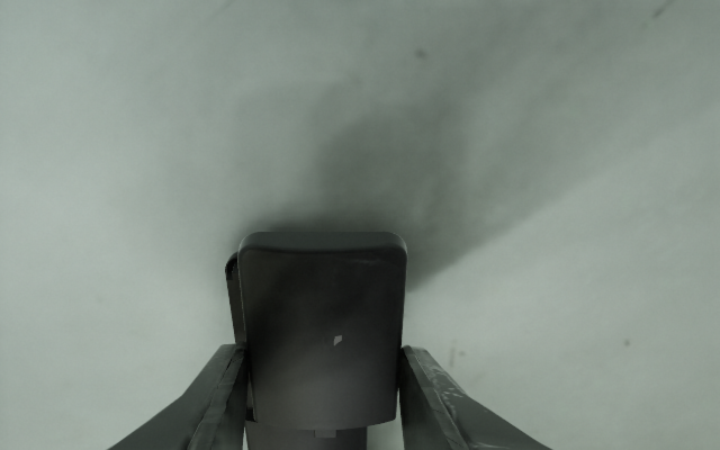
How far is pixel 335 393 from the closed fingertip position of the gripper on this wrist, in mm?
13

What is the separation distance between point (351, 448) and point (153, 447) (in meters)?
0.108

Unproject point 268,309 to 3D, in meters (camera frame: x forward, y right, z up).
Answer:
(0.129, -0.021, -0.020)

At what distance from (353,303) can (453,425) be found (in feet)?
0.144

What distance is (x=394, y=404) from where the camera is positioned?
0.485 feet

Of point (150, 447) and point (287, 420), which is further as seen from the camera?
point (287, 420)

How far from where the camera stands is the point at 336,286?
4.91 inches

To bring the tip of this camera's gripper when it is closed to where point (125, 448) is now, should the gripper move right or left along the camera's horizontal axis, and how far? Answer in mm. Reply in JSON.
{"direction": "left", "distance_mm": 25}

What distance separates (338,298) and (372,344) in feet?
0.056

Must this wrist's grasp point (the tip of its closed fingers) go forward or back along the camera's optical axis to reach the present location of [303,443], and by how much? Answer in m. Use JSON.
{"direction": "forward", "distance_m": 0.034}

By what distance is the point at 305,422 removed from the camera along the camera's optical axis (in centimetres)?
14.6

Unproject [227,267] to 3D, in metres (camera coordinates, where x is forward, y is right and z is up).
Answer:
(0.149, -0.035, -0.011)

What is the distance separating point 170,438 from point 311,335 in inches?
2.03

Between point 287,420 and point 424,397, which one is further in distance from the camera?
point 287,420

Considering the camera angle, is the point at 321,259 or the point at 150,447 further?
the point at 321,259

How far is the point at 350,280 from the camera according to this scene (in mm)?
124

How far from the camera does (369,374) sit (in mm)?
140

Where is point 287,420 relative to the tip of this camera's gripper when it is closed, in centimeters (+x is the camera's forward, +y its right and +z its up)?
(0.7, -1.0, -2.2)

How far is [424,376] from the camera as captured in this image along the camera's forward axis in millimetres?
115

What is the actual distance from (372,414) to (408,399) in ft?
0.080

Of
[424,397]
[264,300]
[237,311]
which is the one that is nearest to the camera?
[424,397]

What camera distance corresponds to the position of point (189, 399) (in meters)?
0.100

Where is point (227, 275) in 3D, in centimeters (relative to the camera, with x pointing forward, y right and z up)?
(15.0, -3.5, -1.3)

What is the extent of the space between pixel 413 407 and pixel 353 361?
0.073 feet

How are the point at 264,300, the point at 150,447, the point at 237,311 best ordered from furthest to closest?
the point at 237,311 → the point at 264,300 → the point at 150,447

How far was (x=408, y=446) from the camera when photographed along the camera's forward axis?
0.127m

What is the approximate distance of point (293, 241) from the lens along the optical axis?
0.404ft
